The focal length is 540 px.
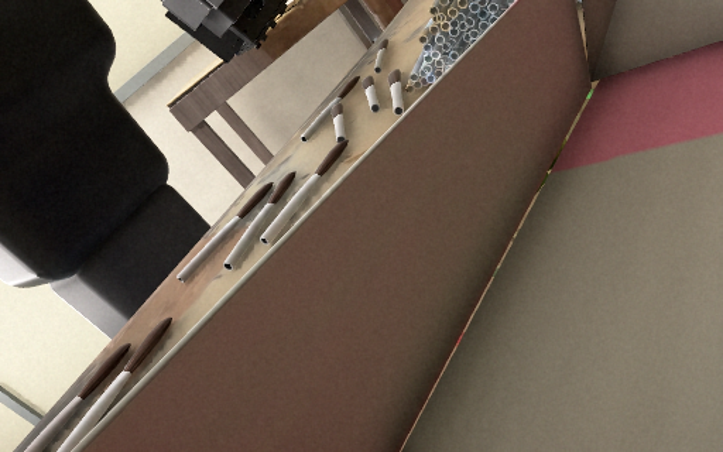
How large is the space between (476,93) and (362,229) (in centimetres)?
3.7

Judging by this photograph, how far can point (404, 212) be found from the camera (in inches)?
2.79

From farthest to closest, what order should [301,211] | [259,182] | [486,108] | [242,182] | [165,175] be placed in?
[242,182]
[165,175]
[259,182]
[301,211]
[486,108]

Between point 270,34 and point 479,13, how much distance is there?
5.041 ft

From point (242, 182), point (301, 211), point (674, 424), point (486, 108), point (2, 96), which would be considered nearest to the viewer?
point (674, 424)

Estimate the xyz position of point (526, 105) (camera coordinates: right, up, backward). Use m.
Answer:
(0.032, 0.023, -0.104)

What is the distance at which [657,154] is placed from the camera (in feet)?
0.30

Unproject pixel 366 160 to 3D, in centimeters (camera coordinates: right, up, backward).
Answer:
(0.1, 0.8, -6.5)

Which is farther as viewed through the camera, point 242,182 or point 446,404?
point 242,182

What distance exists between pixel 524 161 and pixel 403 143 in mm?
41

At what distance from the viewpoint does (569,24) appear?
0.12 metres

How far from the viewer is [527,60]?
0.344ft

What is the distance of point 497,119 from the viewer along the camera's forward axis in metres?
0.09

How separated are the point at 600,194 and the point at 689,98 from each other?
0.03 m

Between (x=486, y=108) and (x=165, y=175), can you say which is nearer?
(x=486, y=108)

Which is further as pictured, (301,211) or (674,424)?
(301,211)

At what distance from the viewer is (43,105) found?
23.86 inches

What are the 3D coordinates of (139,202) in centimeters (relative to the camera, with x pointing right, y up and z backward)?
(-28.6, 3.0, -69.7)

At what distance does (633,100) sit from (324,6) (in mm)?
1652

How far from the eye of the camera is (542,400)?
6.2 cm

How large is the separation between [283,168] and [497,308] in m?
0.23

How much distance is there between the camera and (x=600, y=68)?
0.13 m

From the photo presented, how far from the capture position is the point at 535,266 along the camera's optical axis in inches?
3.31
